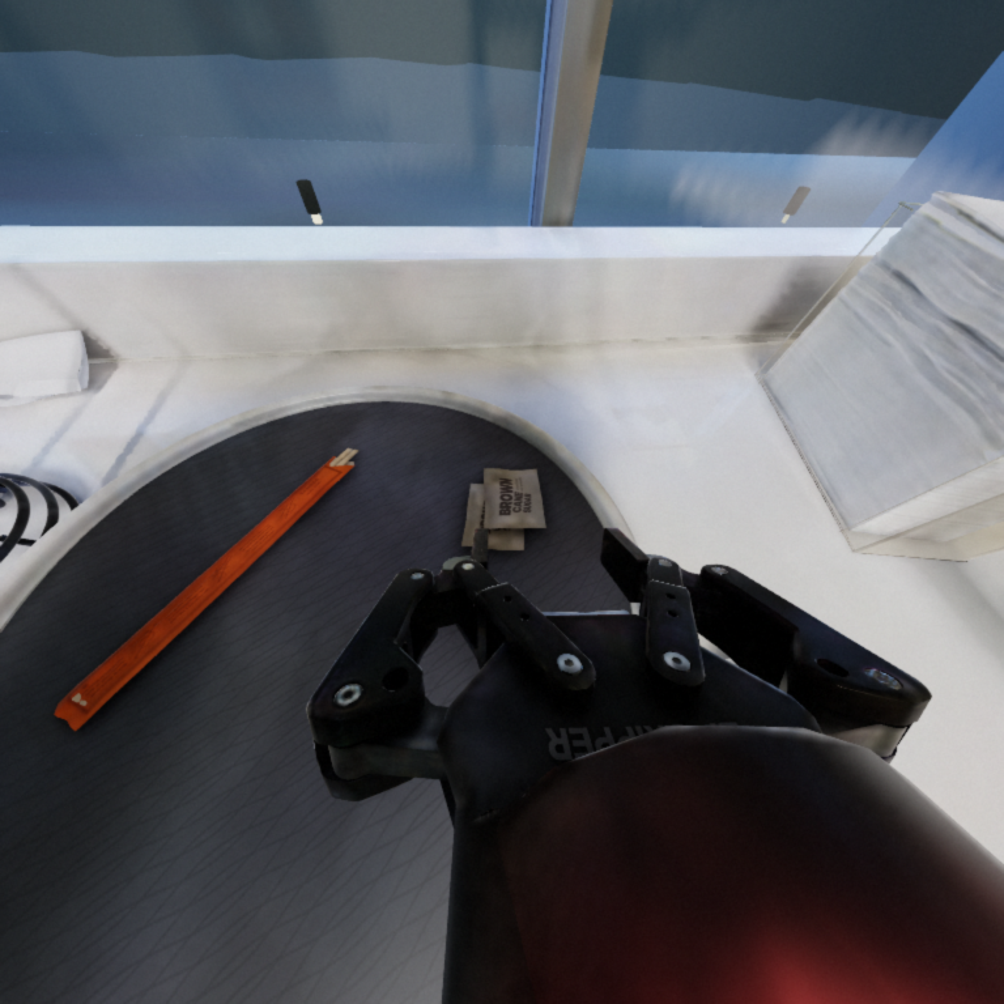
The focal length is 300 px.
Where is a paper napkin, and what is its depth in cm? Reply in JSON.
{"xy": [58, 362], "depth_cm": 33.3}
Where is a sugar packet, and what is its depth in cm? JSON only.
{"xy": [517, 497], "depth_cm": 25.5}
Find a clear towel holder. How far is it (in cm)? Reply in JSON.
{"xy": [932, 526], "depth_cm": 22.9}
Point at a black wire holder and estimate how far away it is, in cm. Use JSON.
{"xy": [15, 531], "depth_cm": 22.2}
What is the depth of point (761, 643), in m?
0.098
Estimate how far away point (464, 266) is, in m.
0.339
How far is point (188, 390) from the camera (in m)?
0.352
